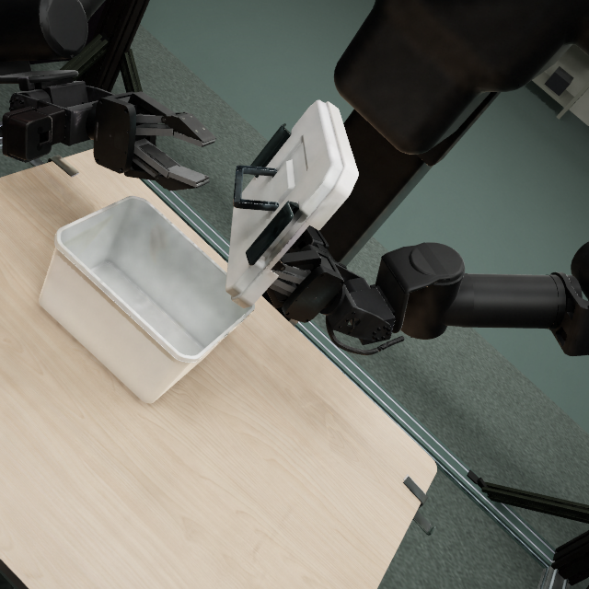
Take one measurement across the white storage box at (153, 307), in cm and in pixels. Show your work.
Physical size: about 24.3 cm
Endpoints: (65, 225), (205, 356)
Apparent size = sqrt((205 - 65)^2 + (356 - 225)^2) = 192 px
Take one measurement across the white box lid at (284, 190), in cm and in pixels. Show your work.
Physical size: about 18.5 cm
Endpoints: (229, 253), (343, 125)
Apparent size = sqrt((343 - 229)^2 + (253 - 125)^2) = 171 px
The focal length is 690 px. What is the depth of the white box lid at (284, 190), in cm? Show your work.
Distance from the camera = focal length * physical size / apparent size = 690 * 18.5 / 171 = 74.6 cm
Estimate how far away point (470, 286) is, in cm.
93.5
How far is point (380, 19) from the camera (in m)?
0.891
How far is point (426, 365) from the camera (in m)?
2.398
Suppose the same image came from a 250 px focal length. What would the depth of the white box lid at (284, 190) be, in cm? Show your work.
Distance from the camera = focal length * physical size / apparent size = 250 * 18.5 / 171 = 27.0 cm
